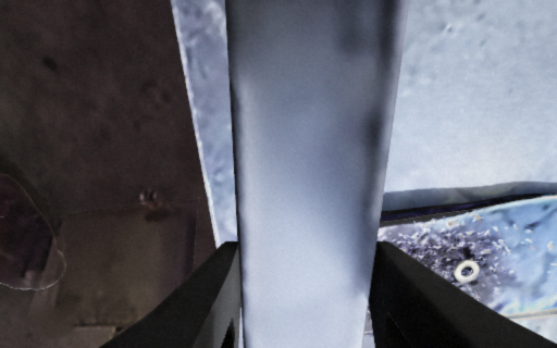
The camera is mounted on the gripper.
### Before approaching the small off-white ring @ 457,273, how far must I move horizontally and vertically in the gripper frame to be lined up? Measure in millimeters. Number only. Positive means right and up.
[117, -143]

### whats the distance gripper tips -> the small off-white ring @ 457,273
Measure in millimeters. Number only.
245

